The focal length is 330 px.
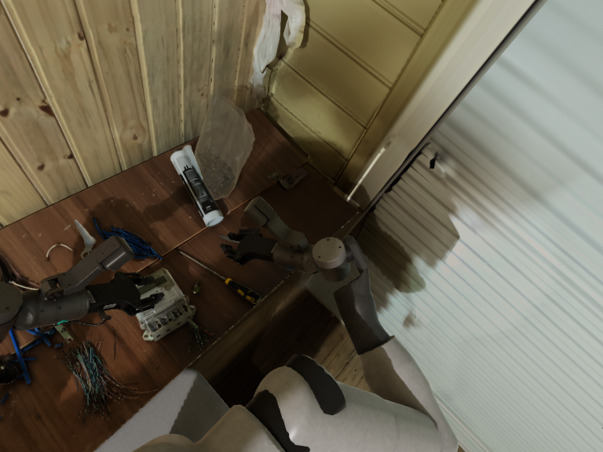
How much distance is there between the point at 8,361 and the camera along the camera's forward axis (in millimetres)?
636

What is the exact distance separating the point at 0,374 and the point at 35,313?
0.25 meters

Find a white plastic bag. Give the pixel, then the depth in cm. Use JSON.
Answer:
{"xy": [272, 16], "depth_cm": 78.4}

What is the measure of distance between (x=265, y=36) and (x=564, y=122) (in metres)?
0.69

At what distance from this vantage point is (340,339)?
1.74m

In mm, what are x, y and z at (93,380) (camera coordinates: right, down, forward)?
(-400, 296, 633)

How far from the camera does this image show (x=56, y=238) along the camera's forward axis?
74.9 cm

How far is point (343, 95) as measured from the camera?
957mm

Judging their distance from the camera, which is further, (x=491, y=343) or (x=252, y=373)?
(x=252, y=373)

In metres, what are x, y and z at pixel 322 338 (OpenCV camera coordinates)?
(0.108, 0.587, 1.716)

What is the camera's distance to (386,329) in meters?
1.50

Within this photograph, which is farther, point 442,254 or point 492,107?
point 442,254

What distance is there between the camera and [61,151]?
0.74 meters

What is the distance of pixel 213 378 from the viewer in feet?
4.56

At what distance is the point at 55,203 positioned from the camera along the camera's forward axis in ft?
2.56

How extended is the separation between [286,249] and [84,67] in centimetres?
53.0

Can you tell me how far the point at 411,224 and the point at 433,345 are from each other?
1.941 feet

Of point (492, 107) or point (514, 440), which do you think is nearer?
point (492, 107)
